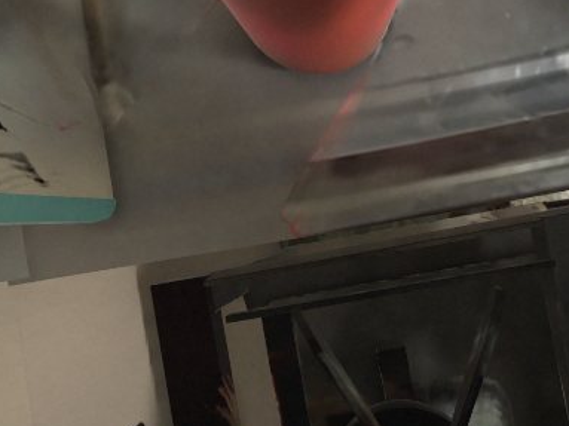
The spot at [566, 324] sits 282 millimeters from the camera.
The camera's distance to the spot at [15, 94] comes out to 184 millimeters.
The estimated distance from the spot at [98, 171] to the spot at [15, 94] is 51 millimeters.
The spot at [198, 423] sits 329 millimeters from the camera.
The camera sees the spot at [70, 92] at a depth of 213 millimeters.
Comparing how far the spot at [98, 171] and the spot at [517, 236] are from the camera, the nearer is the spot at [98, 171].
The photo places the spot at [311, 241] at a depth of 1127 millimeters.
